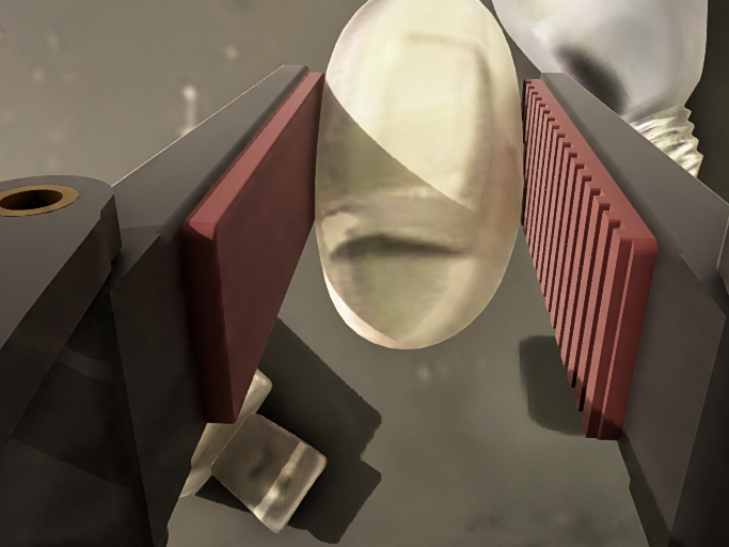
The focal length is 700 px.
If I'm looking through this camera, how far away is the cream inline switch near (454, 113) (meters)? Leave out the unit.
Answer:
0.107
Checking: how far is the spot at pixel (297, 218) from my camera right now (meters)? Leave out the unit.
Answer:
0.100
Between the spot at pixel (541, 82) and the spot at pixel (624, 22), which is at greater depth?
Answer:
spot at pixel (624, 22)
What is the range offset of the spot at pixel (485, 228) behind the spot at pixel (563, 275) (meters)? Leave out the unit.
Answer:
0.026
